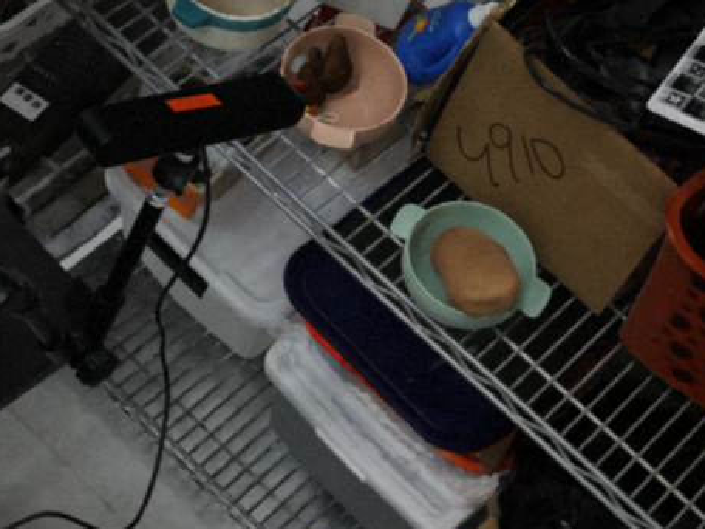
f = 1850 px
- In this image, which is closer: point (201, 508) or point (399, 79)?
- Point (399, 79).
- If I'm looking through this camera, how far away is point (336, 5)?
- 5.9 ft.
- What's the z-distance of point (622, 416) from the camera?
- 6.7 ft.
- What distance separates point (495, 255) from point (583, 269)?
- 0.4 ft.
- camera to point (495, 255) distance pls
- 5.3 ft.
- What distance is point (583, 269) from the camera at?
- 5.5 ft.
- Between point (201, 508) and point (399, 79), what's the distance?
- 2.6 ft.
- Give me the direct distance from point (541, 223) to point (336, 5).
- 1.0 ft.
